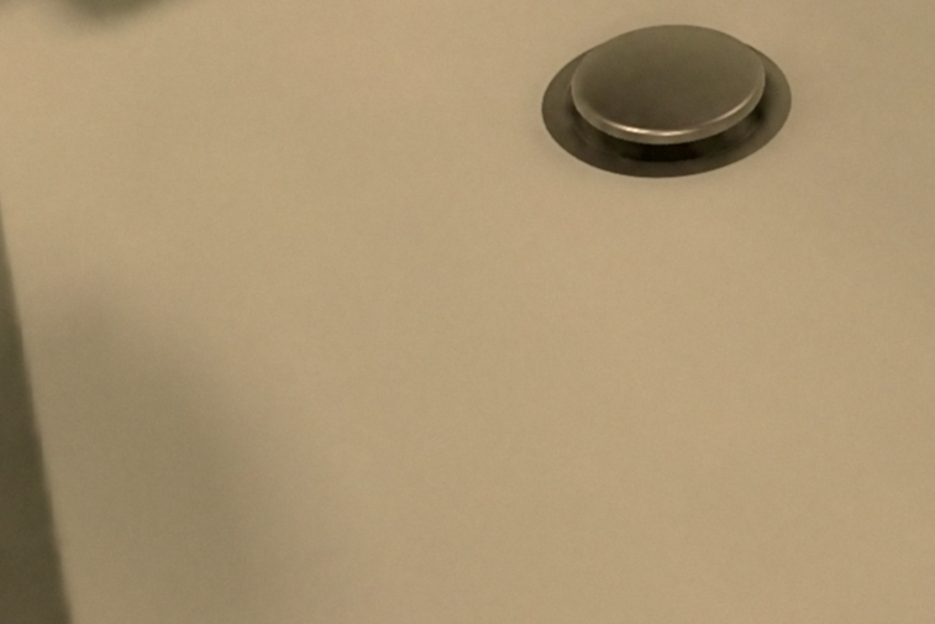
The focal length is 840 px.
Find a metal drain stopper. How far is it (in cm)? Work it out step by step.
Location: (709, 124)
Edges: (542, 101), (791, 101)
Span in pixels = 791 - 542 = 249 px
Actual span ≈ 6.3 cm
Distance = focal length * actual span / span in pixels = 840 * 6.3 / 249 = 21.3 cm
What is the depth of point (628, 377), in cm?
15.5
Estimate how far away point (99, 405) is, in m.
0.172
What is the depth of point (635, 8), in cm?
25.0
